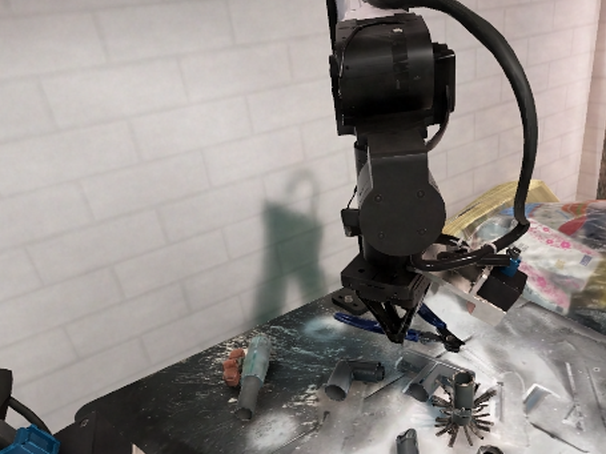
In this picture, how far from the camera is the pipe valve near x=237, y=361?
616 millimetres.
Does point x=104, y=340 or the fringed grey pipe near x=462, y=401 sit farther from the camera?
Point x=104, y=340.
how far is it point x=418, y=47 to the fringed grey pipe near x=462, y=401
339 millimetres.
For this image, is the camera closer to the blue handled cutting pliers near x=450, y=345 or not, when compared with point x=80, y=59? Yes or no?
Yes.
What's the depth to point x=244, y=40?
851 millimetres.
What is the true 3D distance from the pipe valve near x=237, y=361 to the blue handled cutting pliers near x=450, y=345?
302 millimetres.
Which one is closer to the lens, point x=418, y=47 or point x=526, y=257, in this image?
Point x=418, y=47.
If you measured from the camera, how much farther would point x=513, y=41 be than point x=260, y=350?
579 millimetres.
